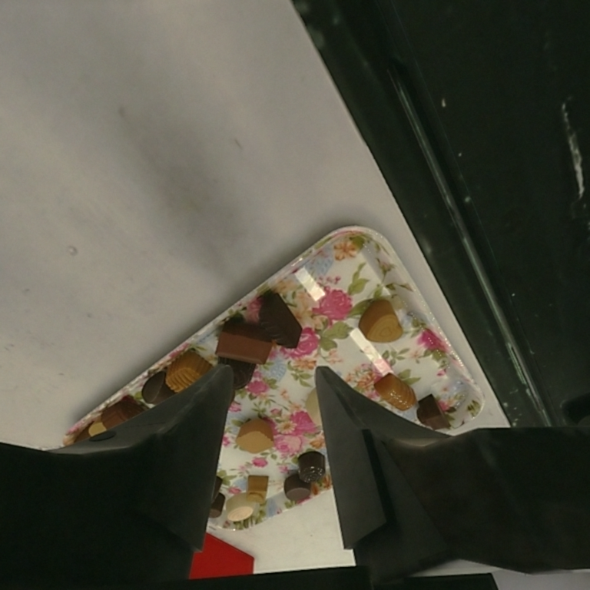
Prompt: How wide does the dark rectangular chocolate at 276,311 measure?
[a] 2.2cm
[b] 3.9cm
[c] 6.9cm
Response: a

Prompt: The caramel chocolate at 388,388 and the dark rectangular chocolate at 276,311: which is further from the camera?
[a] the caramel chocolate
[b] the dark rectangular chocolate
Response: a

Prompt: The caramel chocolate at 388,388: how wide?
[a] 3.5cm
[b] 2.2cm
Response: b

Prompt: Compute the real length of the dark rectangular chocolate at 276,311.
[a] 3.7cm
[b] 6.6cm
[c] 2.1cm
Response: a

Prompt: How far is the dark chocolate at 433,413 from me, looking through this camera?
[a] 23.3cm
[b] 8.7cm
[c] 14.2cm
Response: a

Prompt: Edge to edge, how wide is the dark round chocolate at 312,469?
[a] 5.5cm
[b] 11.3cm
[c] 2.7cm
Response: c

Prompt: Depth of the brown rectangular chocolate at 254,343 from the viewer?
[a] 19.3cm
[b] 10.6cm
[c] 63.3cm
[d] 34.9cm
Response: a

